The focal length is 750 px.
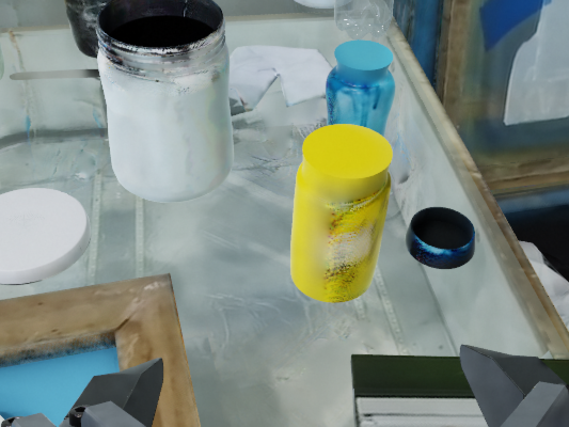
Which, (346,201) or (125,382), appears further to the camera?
(346,201)

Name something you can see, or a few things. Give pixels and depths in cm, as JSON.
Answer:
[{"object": "small blue jar", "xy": [363, 97], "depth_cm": 56.6}, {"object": "yellow jar", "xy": [328, 196], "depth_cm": 44.0}]

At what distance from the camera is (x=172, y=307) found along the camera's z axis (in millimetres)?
469

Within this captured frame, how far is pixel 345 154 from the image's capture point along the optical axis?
17.45 inches

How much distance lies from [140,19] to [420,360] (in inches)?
12.19

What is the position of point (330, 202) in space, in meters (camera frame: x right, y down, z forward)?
(0.027, -0.007, 0.440)

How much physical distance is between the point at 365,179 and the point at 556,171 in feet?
2.750

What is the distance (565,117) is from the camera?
112.7 centimetres

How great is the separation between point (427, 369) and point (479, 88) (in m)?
0.702

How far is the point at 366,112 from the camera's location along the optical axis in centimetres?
57.3

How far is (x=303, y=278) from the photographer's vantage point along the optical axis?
49.2 cm

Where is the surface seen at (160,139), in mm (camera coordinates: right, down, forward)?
(-86, -51, 523)

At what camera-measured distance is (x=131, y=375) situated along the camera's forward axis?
0.626 ft

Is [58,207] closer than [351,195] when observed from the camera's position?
No

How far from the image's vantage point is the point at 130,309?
0.467 metres

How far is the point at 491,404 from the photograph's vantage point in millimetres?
195

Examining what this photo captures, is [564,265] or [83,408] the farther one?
[564,265]

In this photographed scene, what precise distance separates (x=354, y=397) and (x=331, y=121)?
0.805 ft
